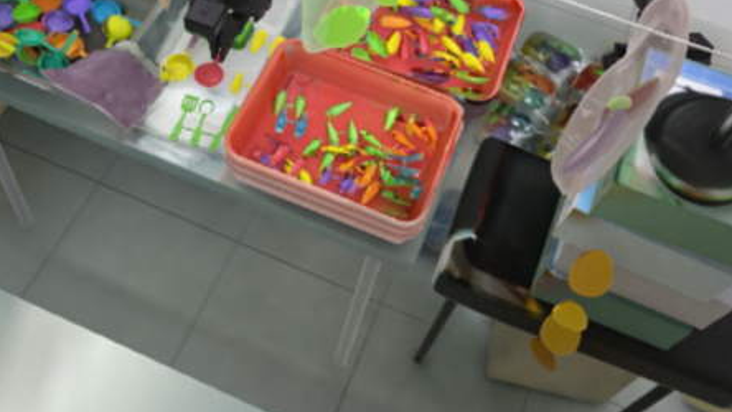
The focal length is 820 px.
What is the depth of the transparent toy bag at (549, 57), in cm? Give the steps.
Actual size ≈ 13.9 cm
Edge pixels: (524, 41), (576, 75)
Apparent size = √((576 - 524)² + (75 - 41)²) = 62 px
Depth = focal length · actual size / apparent size = 820 · 13.9 / 62 = 183.8 cm
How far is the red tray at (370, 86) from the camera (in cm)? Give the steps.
Actual size ≈ 26.5 cm
Edge pixels: (244, 98), (441, 177)
Apparent size = √((441 - 244)² + (177 - 98)²) = 212 px
Depth = focal length · actual size / apparent size = 820 · 26.5 / 212 = 102.5 cm
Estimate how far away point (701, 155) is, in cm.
84.8
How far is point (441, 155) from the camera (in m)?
1.03
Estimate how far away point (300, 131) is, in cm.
107.0
